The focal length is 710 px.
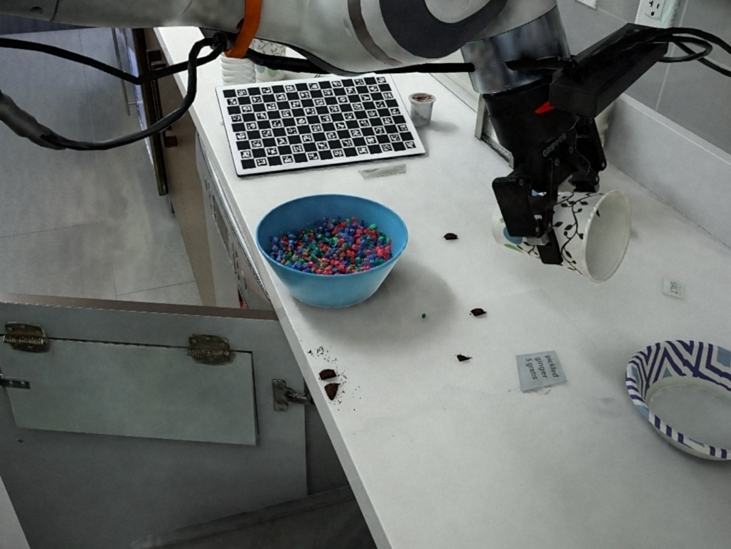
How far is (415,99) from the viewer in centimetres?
119.7

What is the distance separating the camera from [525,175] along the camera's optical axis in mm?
620

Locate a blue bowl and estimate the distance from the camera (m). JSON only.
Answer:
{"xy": [324, 292], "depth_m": 0.770}

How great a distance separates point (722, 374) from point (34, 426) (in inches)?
33.71

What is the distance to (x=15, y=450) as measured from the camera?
102.5 cm

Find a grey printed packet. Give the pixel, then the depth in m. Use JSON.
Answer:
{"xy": [530, 368], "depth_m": 0.730}

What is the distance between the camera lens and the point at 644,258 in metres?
0.905

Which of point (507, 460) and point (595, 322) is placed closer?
point (507, 460)

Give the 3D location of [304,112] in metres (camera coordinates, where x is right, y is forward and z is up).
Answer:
(-0.099, 1.140, 0.261)

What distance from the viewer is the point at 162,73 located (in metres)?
0.479

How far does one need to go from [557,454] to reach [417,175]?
1.768ft

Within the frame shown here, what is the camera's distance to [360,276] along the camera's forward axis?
750 millimetres

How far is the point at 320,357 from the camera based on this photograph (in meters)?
0.739

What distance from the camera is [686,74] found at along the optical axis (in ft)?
3.172

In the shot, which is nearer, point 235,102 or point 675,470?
point 675,470

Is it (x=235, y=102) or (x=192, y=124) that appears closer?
(x=235, y=102)

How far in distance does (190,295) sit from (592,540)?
180.7 cm

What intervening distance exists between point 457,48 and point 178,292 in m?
1.828

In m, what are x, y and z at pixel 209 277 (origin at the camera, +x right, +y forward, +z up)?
(-0.371, 1.679, -0.006)

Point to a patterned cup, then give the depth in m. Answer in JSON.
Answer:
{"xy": [577, 235], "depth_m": 0.641}
